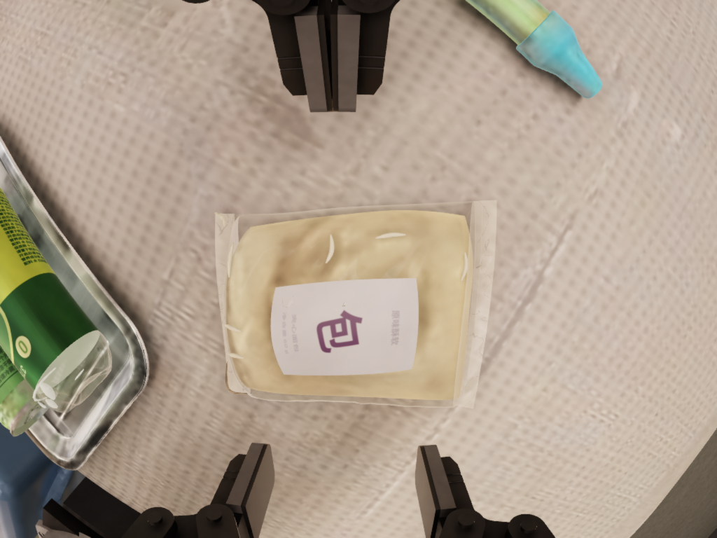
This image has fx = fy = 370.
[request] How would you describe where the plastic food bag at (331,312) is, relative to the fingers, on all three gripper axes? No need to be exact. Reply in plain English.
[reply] 1 cm to the left, 6 cm up and 3 cm forward from the fingertips.
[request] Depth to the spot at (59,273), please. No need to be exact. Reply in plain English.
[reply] 19 cm.
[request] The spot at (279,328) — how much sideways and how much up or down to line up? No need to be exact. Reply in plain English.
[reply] 3 cm to the left and 5 cm up, then it's aligned.
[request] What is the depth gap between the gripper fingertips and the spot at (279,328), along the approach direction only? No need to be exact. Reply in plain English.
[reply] 3 cm in the pointing direction.
